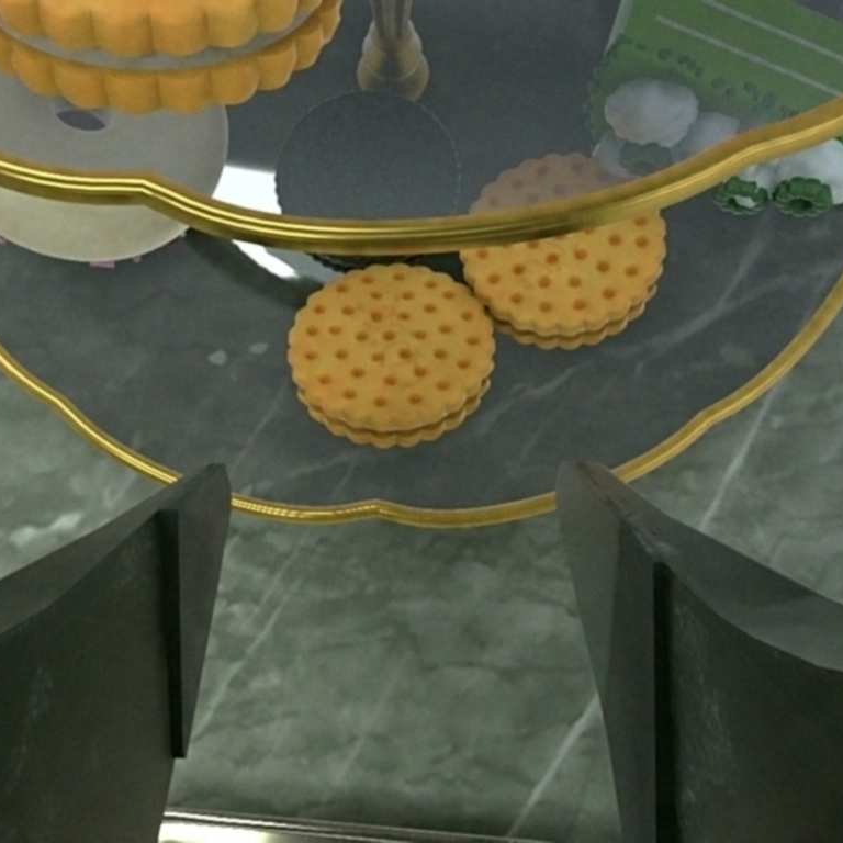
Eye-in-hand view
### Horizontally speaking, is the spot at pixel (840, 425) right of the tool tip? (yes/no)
yes

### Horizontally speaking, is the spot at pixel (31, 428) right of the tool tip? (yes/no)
no

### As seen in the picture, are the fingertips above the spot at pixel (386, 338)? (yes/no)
no

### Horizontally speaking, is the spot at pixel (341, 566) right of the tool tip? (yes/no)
no

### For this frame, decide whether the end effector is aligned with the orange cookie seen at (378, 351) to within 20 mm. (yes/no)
no

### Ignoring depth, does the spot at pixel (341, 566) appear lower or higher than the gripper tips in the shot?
lower

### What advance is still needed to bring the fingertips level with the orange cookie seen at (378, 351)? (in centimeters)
5

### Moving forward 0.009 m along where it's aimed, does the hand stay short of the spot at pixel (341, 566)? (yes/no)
yes

